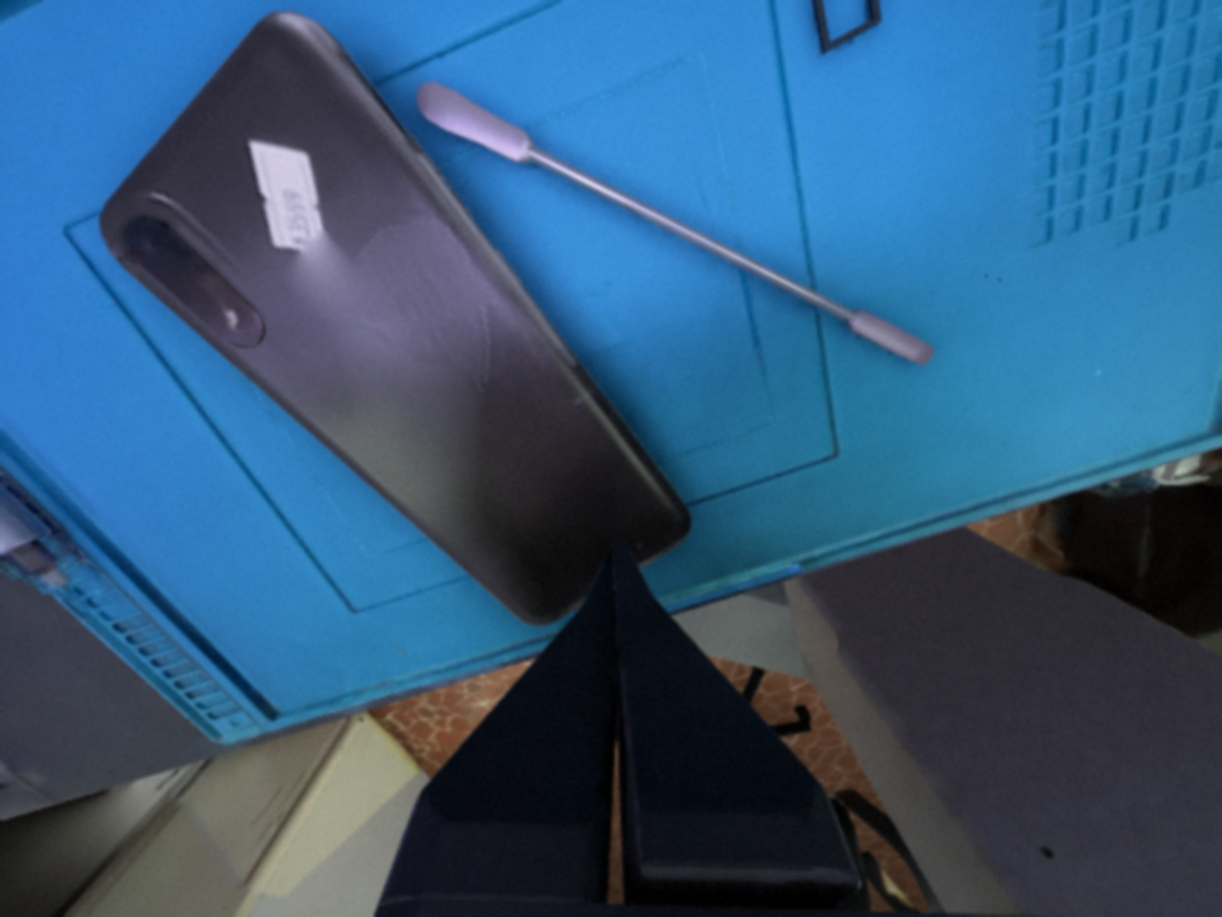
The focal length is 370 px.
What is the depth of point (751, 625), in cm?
64.2
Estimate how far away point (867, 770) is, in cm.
31.5
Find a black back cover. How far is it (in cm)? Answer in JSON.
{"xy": [279, 277], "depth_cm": 9.1}
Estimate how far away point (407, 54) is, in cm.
8.9
